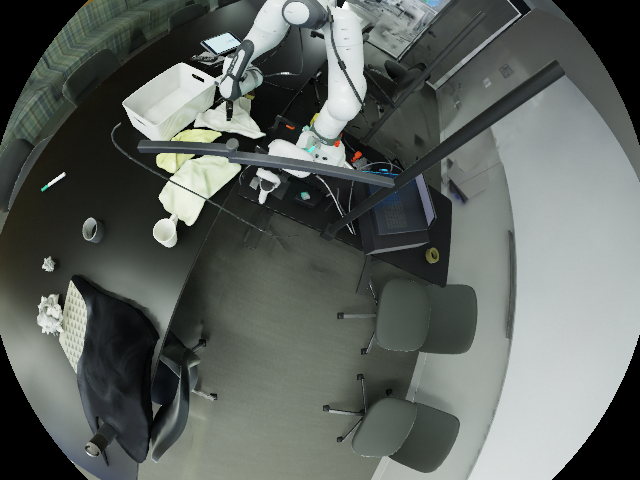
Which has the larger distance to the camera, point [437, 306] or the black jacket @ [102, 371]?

Point [437, 306].

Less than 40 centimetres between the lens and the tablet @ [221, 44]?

No.

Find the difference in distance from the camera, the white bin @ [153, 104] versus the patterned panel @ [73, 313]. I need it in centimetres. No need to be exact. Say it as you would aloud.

Thirty-three centimetres.

